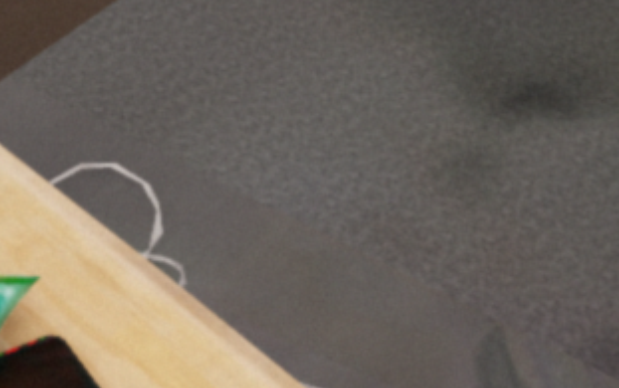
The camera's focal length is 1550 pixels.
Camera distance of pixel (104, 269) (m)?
It's roughly 1.09 m from the lens.
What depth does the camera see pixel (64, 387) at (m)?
0.99 m, roughly.
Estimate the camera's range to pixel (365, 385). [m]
It's 2.33 m away.
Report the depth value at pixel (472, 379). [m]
2.36 m or so.
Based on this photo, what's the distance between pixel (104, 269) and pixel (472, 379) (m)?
They're about 1.35 m apart.
